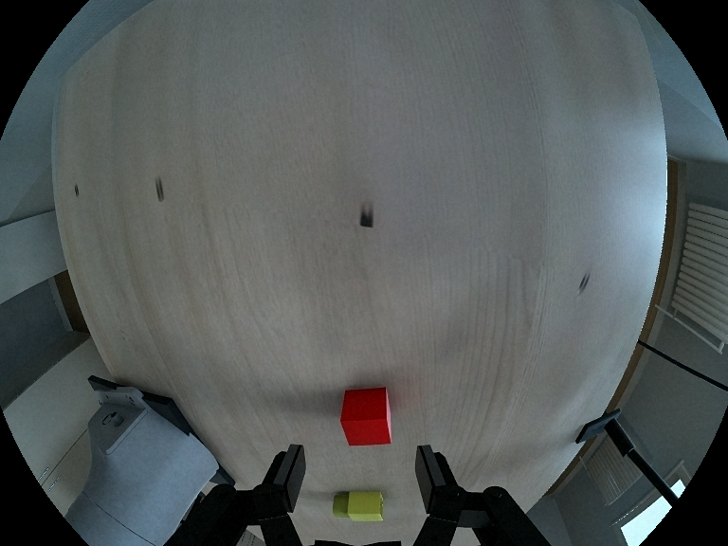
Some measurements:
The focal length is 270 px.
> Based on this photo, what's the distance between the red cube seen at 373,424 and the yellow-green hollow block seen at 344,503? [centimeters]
18.8 centimeters
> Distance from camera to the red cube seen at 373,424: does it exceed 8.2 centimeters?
yes
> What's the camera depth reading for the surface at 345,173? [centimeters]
13.3 centimeters
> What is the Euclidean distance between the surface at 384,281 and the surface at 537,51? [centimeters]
17.7 centimeters
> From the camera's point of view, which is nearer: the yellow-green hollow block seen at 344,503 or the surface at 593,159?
the surface at 593,159
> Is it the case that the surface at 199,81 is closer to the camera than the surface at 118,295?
yes
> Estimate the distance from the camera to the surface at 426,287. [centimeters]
15.1 centimeters
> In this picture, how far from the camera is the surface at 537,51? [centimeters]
9.7 centimeters
